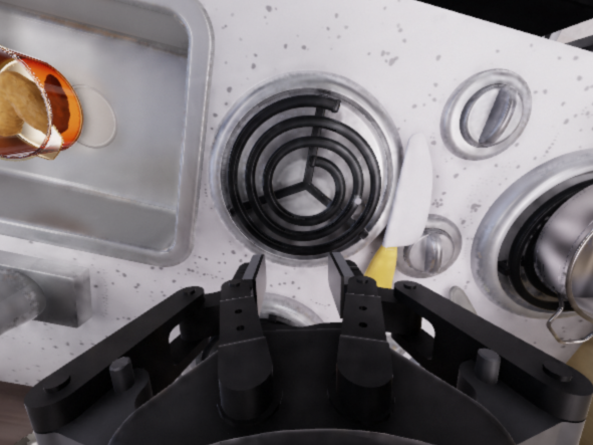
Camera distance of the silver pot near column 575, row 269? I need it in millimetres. 182 mm.
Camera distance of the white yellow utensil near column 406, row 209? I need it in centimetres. 17.2 cm.
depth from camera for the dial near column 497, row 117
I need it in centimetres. 15.1 cm.
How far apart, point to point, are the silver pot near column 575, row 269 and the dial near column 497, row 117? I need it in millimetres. 125 mm.
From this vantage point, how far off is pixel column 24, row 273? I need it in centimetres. 19.0 cm.
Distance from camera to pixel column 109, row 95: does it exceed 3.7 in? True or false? True.
